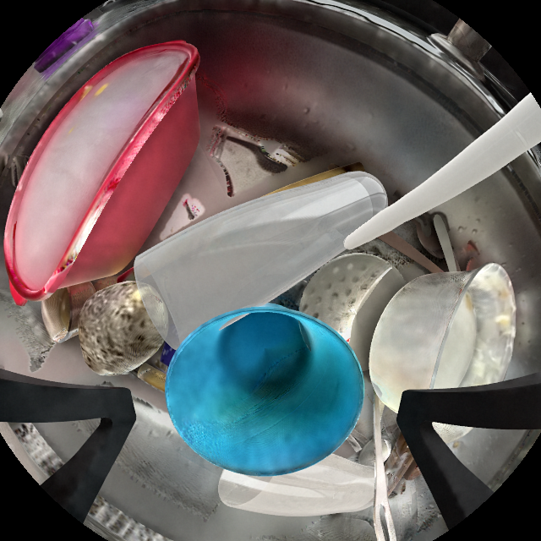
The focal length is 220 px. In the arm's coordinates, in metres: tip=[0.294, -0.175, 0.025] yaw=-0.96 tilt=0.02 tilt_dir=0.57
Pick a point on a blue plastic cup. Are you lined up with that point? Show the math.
Blue plastic cup: pixel (254, 379)
Where the gripper would land: (267, 348)
Offset right in the image: about -0.010 m
Offset up in the image: about -0.027 m
Image right, in the arm's axes = (cos(yaw), sin(yaw)) = (cos(-0.96), sin(-0.96)) = (0.574, -0.819)
Image up, in the arm's axes = (-sin(yaw), cos(yaw)) = (0.819, 0.574)
Move = offset right * image right + offset up * image up = -0.010 * (0.574, -0.819) + (-0.027) * (0.819, 0.574) = (-0.028, -0.007) m
Goal = tip + move = (0.294, -0.175) + (-0.028, -0.007) = (0.266, -0.182) m
Distance to move = sqrt((-0.028)^2 + (-0.007)^2) = 0.029 m
Lined up (within 0.02 m)? 0.029 >= 0.02, so no
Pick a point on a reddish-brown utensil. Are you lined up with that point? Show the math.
Reddish-brown utensil: pixel (391, 237)
Where the gripper would land: (267, 348)
Offset right in the image: about 0.106 m
Offset up in the image: about 0.087 m
Image right, in the arm's axes = (cos(yaw), sin(yaw)) = (cos(-0.96), sin(-0.96)) = (0.574, -0.819)
Image up, in the arm's axes = (-sin(yaw), cos(yaw)) = (0.819, 0.574)
Move = offset right * image right + offset up * image up = 0.106 * (0.574, -0.819) + 0.087 * (0.819, 0.574) = (0.132, -0.037) m
Goal = tip + move = (0.294, -0.175) + (0.132, -0.037) = (0.426, -0.212) m
Distance to move = sqrt(0.132^2 + (-0.037)^2) = 0.137 m
Lined up (within 0.02 m)? 0.137 >= 0.02, so no
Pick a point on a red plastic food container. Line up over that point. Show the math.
Red plastic food container: pixel (82, 155)
Where the gripper would land: (267, 348)
Offset right in the image: about -0.117 m
Offset up in the image: about 0.124 m
Image right, in the arm's axes = (cos(yaw), sin(yaw)) = (cos(-0.96), sin(-0.96)) = (0.574, -0.819)
Image up, in the arm's axes = (-sin(yaw), cos(yaw)) = (0.819, 0.574)
Move = offset right * image right + offset up * image up = -0.117 * (0.574, -0.819) + 0.124 * (0.819, 0.574) = (0.034, 0.167) m
Goal = tip + move = (0.294, -0.175) + (0.034, 0.167) = (0.328, -0.008) m
Distance to move = sqrt(0.034^2 + 0.167^2) = 0.170 m
Lined up before moving (within 0.02 m)? 0.170 >= 0.02, so no
